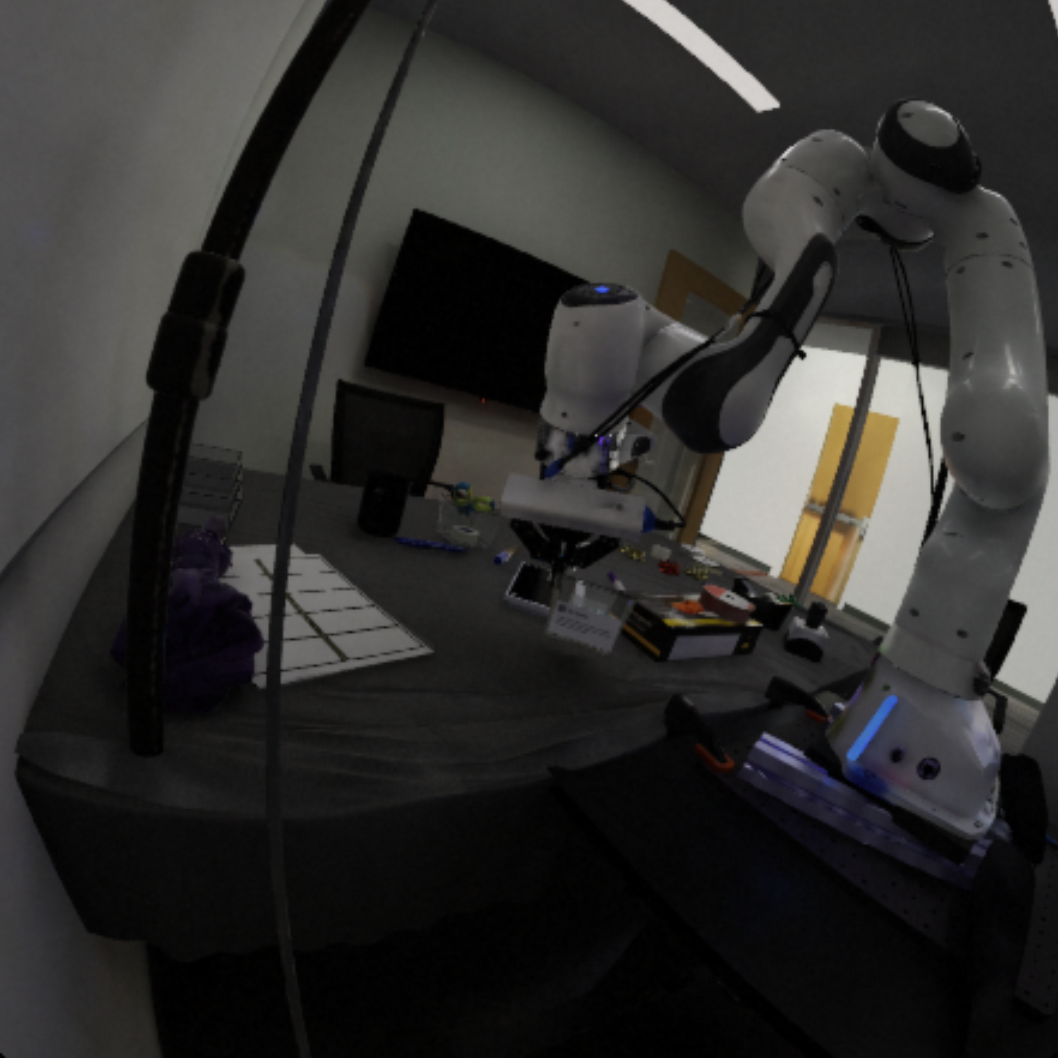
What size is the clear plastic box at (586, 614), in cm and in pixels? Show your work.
Physical span ≈ 9.1 cm
Endpoints: (549, 602), (623, 626)
Span in the image = √((623 − 549)² + (626 − 602)²) = 78 px
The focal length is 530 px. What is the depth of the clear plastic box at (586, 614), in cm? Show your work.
Depth = focal length × physical span ÷ span in the image = 530 × 9.1 ÷ 78 = 61.8 cm
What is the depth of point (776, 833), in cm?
37.2
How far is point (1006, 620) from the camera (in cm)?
128.9
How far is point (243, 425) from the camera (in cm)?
207.1
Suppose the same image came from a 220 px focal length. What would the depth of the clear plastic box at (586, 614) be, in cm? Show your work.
Depth = focal length × physical span ÷ span in the image = 220 × 9.1 ÷ 78 = 25.7 cm
